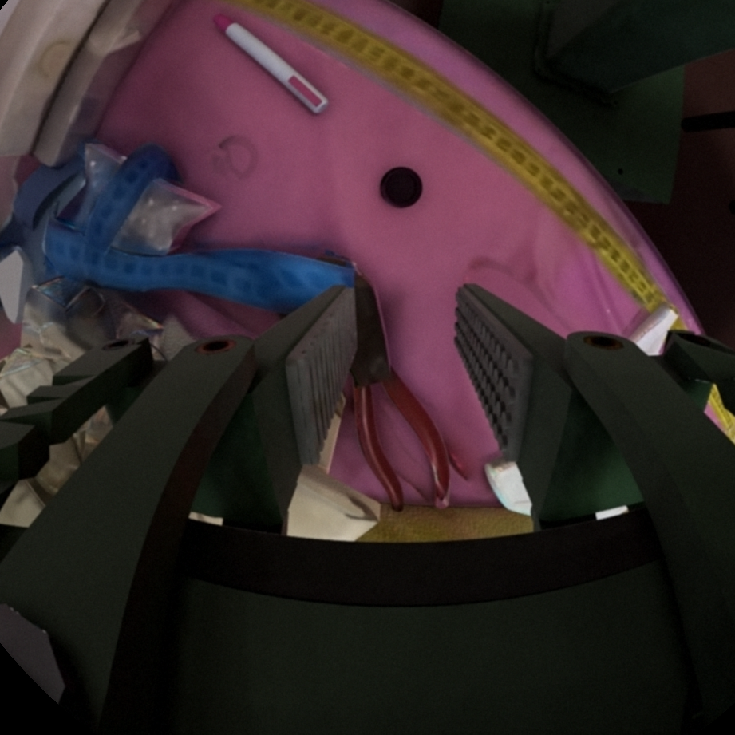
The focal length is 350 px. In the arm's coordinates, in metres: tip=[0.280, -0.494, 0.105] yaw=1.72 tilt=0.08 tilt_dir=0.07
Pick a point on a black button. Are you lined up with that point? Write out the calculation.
Black button: at (394, 188)
Spot straight below the gripper: (404, 276)
Offset right in the picture ≈ -0.004 m
Offset up in the picture ≈ 0.045 m
Picture right, in the arm's axes = (cos(yaw), sin(yaw)) = (cos(1.72), sin(1.72)) = (-0.149, 0.989)
Picture up, in the arm's axes = (-sin(yaw), cos(yaw)) = (-0.989, -0.149)
Move = offset right * picture right + offset up * picture up = -0.004 * (-0.149, 0.989) + 0.045 * (-0.989, -0.149) = (-0.044, -0.011) m
Target = tip + move = (0.280, -0.494) + (-0.044, -0.011) = (0.236, -0.505) m
Length of the move = sqrt((-0.044)^2 + (-0.011)^2) = 0.045 m
Lined up (within 0.02 m)? 0.045 >= 0.02, so no
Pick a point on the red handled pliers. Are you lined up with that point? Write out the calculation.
Red handled pliers: at (370, 361)
Spot straight below the gripper: (404, 276)
Offset right in the picture ≈ -0.019 m
Offset up in the picture ≈ -0.044 m
Picture right, in the arm's axes = (cos(yaw), sin(yaw)) = (cos(1.72), sin(1.72)) = (-0.149, 0.989)
Picture up, in the arm's axes = (-sin(yaw), cos(yaw)) = (-0.989, -0.149)
Move = offset right * picture right + offset up * picture up = -0.019 * (-0.149, 0.989) + (-0.044) * (-0.989, -0.149) = (0.046, -0.012) m
Target = tip + move = (0.280, -0.494) + (0.046, -0.012) = (0.326, -0.506) m
Length of the move = sqrt(0.046^2 + (-0.012)^2) = 0.048 m
Lined up (within 0.02 m)? 0.048 >= 0.02, so no
